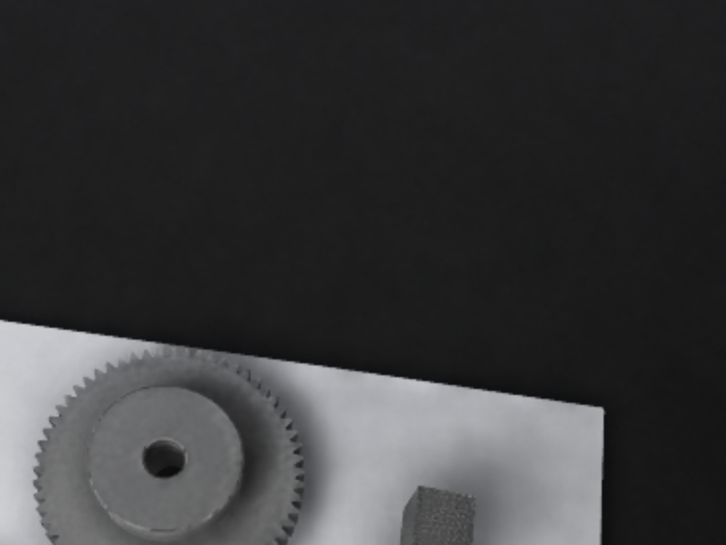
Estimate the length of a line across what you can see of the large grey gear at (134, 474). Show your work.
Real span ~ 6.2 cm
Opposite edges: (37, 460), (301, 498)
Apparent span = sqrt((301 - 37)**2 + (498 - 460)**2) = 267 px
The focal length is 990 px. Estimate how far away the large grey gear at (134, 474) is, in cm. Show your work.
Distance = focal length * real span / apparent span = 990 * 6.2 / 267 = 23.0 cm
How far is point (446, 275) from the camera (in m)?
0.264
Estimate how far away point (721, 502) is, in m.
0.241
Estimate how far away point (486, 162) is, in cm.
27.7
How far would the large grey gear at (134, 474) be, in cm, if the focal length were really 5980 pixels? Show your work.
Distance = focal length * real span / apparent span = 5980 * 6.2 / 267 = 138.9 cm
